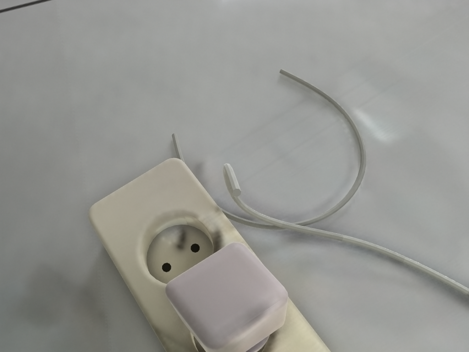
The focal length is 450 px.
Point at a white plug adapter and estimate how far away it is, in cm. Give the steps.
Position in the image: (227, 309)
Edge pixels: (191, 333), (270, 272)
Size in the image = √((270 − 191)² + (333 − 272)²) = 100 px
Physical size ≈ 3.6 cm
Distance = focal length × physical size / size in the image = 450 × 3.6 / 100 = 16.2 cm
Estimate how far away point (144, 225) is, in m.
0.236
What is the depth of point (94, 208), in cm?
24.2
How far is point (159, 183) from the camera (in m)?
0.248
